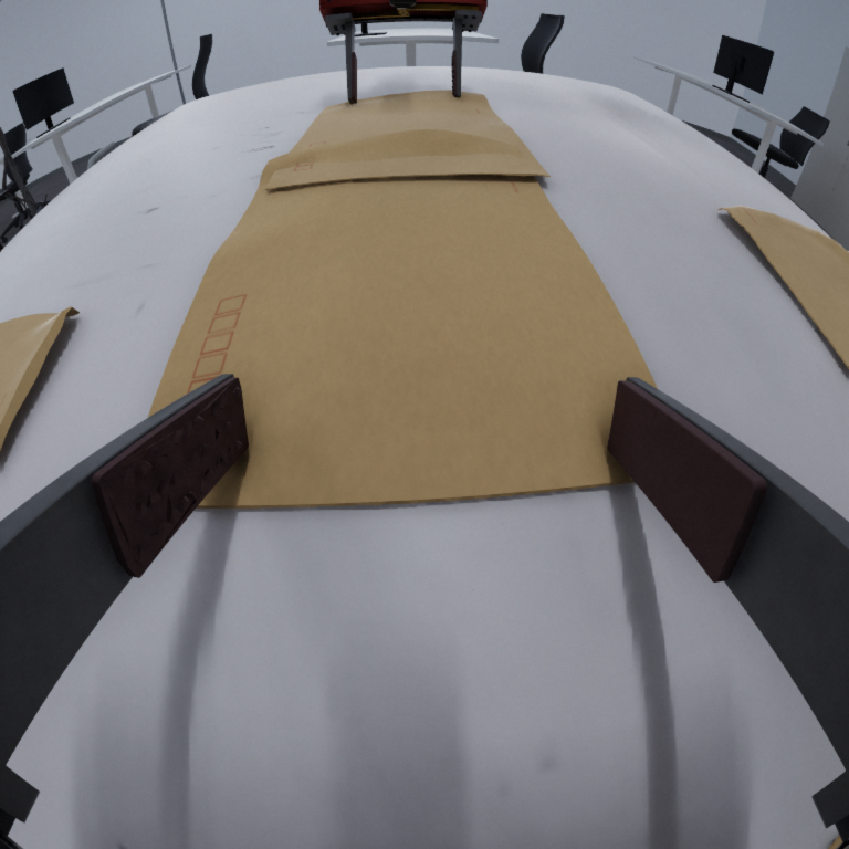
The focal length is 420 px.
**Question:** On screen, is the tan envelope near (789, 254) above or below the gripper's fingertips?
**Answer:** above

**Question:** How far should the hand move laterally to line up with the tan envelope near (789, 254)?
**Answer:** right: 22.9 centimeters

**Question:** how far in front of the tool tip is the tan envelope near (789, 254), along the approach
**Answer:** 11.1 centimeters

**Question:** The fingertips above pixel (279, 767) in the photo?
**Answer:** yes

